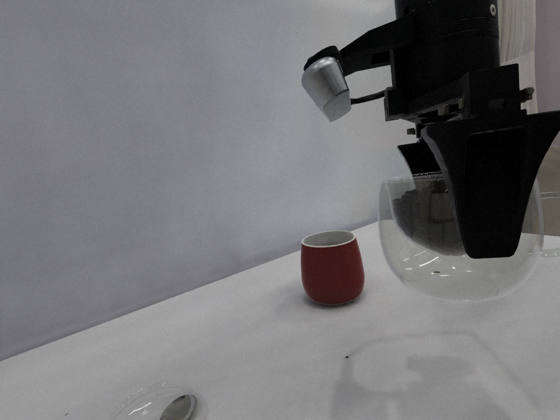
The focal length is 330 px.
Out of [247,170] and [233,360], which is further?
[247,170]

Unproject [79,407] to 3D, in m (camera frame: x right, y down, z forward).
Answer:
(-0.206, 0.203, 0.335)

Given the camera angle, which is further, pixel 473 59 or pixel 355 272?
pixel 355 272

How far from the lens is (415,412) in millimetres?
270

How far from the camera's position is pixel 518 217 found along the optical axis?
0.161m

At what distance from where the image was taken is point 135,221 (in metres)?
0.553

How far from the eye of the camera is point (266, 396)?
31.2 cm

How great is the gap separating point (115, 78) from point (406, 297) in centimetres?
55.8

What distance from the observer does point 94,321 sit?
0.527 m

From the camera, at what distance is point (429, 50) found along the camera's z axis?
0.192 metres

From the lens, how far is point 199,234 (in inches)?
24.38

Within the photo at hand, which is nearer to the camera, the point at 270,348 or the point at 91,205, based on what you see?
the point at 270,348

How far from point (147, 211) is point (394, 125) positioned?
0.711 metres

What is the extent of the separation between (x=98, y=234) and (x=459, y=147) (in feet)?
1.742

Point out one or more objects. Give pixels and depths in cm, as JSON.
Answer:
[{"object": "red cup", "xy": [325, 277], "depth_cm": 44.8}]

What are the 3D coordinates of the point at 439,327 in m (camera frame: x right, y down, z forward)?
(0.187, 0.137, 0.380)

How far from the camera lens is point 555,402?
10.22 inches

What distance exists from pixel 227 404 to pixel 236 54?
59.1 centimetres
